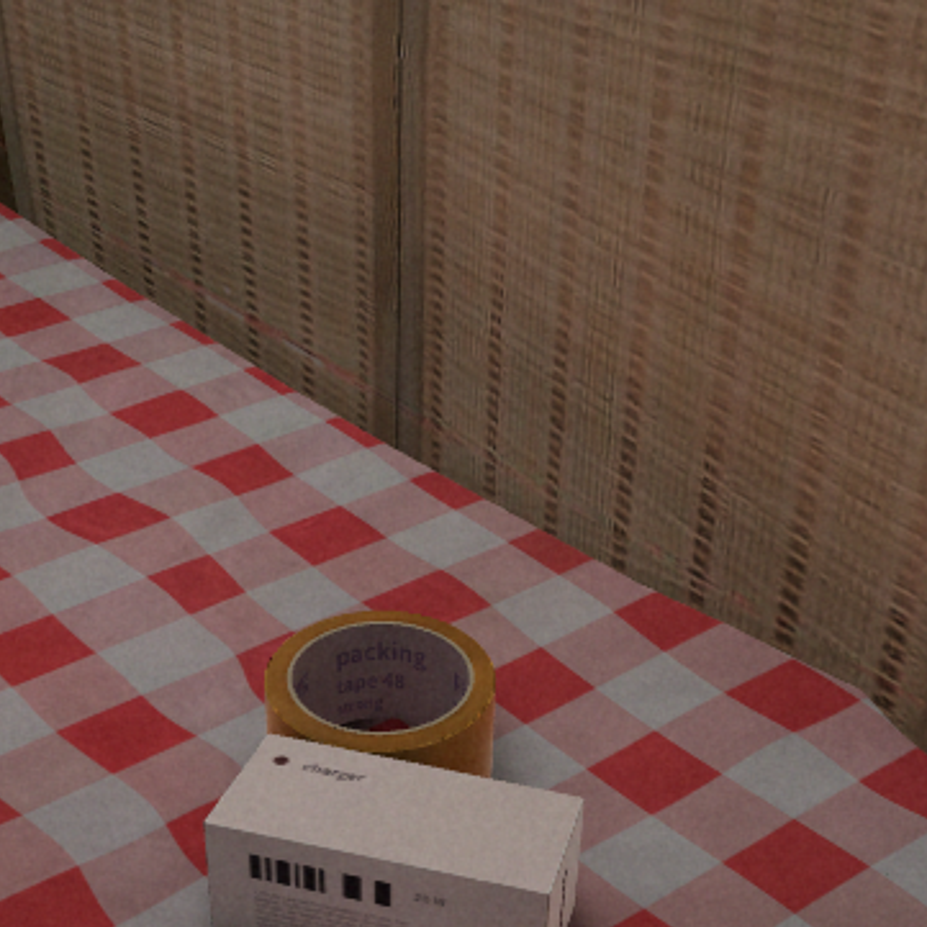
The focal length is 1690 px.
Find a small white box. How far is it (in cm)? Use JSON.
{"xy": [422, 838], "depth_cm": 66.9}
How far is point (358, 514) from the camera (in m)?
0.968
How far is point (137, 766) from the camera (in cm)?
77.9
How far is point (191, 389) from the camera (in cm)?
106.7
